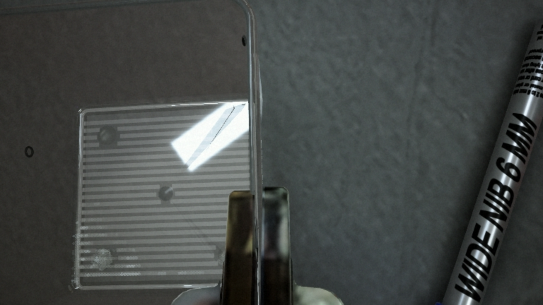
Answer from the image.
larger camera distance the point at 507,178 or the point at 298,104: point at 298,104
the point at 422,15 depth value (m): 0.210
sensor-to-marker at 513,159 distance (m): 0.184
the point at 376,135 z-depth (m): 0.205
